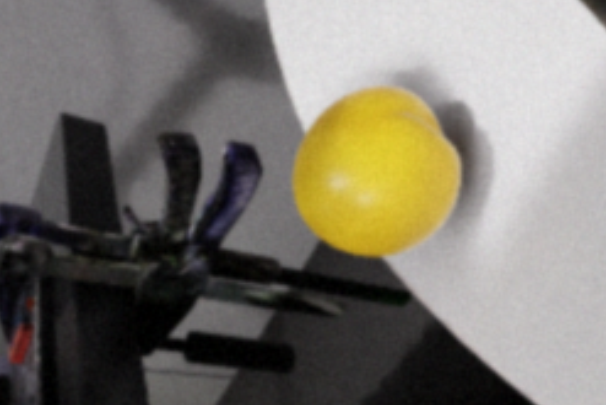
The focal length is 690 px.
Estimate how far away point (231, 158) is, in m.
0.42
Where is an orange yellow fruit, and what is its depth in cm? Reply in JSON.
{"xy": [396, 155], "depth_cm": 22.0}
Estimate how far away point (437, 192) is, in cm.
22.4
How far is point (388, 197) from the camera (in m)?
0.22
